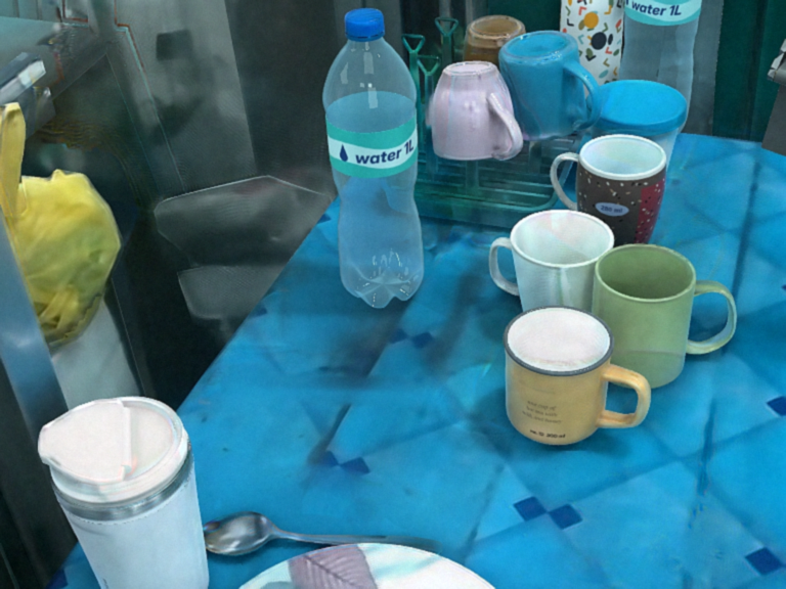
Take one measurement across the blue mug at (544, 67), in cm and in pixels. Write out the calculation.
True size ~ 11.3 cm
Endpoints: (533, 31), (567, 134)
Size in the image = sqrt((567 - 533)**2 + (134 - 31)**2) = 108 px
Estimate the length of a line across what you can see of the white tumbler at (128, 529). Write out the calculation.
True size ~ 7.7 cm
Endpoints: (81, 544), (199, 507)
Size in the image = sqrt((199 - 81)**2 + (544 - 507)**2) = 124 px
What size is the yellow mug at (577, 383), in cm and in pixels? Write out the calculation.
True size ~ 10.6 cm
Endpoints: (574, 306), (580, 440)
Size in the image = sqrt((580 - 574)**2 + (440 - 306)**2) = 134 px
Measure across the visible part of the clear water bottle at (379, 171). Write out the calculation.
True size ~ 7.3 cm
Endpoints: (332, 174), (417, 170)
Size in the image = sqrt((417 - 332)**2 + (174 - 170)**2) = 85 px
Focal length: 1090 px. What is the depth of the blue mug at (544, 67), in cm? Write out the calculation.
Depth = focal length * true size / size in the image = 1090 * 11.3 / 108 = 114.0 cm
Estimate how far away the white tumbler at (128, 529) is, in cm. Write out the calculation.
Depth = focal length * true size / size in the image = 1090 * 7.7 / 124 = 67.7 cm
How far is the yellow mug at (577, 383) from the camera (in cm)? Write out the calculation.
Depth = focal length * true size / size in the image = 1090 * 10.6 / 134 = 86.2 cm
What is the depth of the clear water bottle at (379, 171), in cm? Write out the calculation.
Depth = focal length * true size / size in the image = 1090 * 7.3 / 85 = 93.6 cm
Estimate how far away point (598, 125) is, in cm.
110.5
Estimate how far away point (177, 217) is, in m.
1.619
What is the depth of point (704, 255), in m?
1.057
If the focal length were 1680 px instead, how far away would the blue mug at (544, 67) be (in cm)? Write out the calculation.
Depth = focal length * true size / size in the image = 1680 * 11.3 / 108 = 175.8 cm
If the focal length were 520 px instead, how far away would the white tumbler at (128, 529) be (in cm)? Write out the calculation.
Depth = focal length * true size / size in the image = 520 * 7.7 / 124 = 32.3 cm
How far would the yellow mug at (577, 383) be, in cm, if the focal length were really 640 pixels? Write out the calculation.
Depth = focal length * true size / size in the image = 640 * 10.6 / 134 = 50.6 cm
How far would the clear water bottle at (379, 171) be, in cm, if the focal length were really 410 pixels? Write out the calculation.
Depth = focal length * true size / size in the image = 410 * 7.3 / 85 = 35.2 cm
